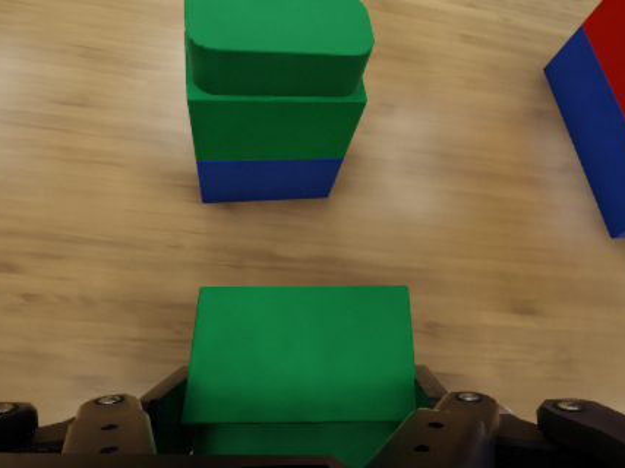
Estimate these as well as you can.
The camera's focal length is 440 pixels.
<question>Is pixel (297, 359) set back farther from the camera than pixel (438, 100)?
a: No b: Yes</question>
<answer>a: No</answer>
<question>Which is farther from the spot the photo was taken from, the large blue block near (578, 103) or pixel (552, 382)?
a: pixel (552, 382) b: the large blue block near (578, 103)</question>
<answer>b: the large blue block near (578, 103)</answer>
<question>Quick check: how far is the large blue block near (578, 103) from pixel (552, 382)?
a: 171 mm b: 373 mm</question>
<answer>a: 171 mm</answer>
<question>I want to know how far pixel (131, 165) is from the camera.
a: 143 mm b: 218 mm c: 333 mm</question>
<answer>b: 218 mm</answer>
